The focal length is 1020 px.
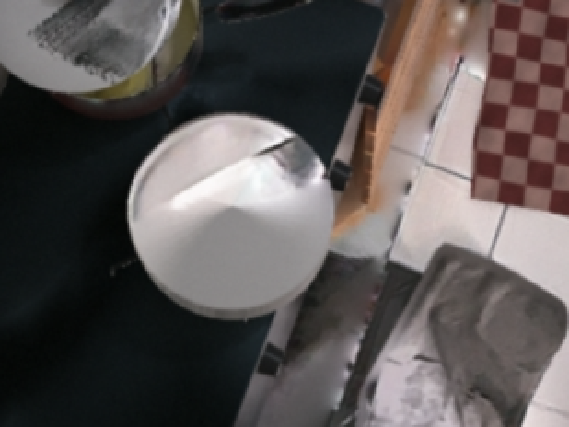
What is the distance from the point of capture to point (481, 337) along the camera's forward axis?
1938 mm

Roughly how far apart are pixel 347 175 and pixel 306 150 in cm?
14.8

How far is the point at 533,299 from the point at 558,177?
0.843 feet

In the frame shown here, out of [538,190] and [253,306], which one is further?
[538,190]

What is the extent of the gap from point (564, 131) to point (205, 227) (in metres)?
1.246

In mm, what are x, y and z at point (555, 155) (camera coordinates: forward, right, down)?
(2035, 547, -118)

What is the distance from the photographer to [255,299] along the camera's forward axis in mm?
986

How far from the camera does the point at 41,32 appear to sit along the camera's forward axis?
1020 mm

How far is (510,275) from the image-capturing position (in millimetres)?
1971

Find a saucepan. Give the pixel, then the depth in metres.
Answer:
[92,109], 1.051 metres

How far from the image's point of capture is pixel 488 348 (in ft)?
6.335

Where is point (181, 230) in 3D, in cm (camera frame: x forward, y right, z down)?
(99.8, -9.8, 1.7)

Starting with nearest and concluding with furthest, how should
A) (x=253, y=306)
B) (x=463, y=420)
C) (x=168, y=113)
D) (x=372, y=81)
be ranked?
(x=253, y=306) → (x=168, y=113) → (x=372, y=81) → (x=463, y=420)

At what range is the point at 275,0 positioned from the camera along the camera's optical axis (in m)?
1.020

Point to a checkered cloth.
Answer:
(557,129)

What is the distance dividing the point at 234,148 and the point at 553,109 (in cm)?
120.4

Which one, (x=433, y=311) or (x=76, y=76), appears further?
(x=433, y=311)

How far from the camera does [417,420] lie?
189.9cm

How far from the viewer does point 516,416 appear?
190.7 cm
